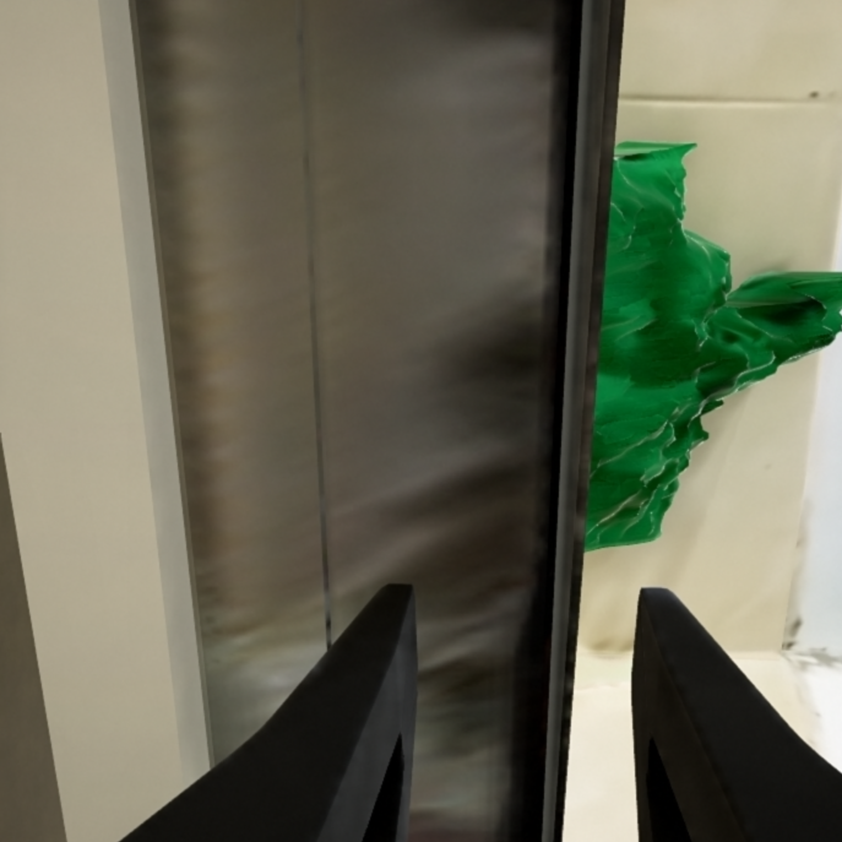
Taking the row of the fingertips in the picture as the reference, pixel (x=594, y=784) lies below it.
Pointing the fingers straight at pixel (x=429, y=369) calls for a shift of 1cm to the left and 2cm up.
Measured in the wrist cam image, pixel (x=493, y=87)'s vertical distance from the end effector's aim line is 5cm up.
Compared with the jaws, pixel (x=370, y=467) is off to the left.
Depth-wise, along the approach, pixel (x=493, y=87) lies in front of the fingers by 2cm.
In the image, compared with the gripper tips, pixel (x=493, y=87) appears higher.
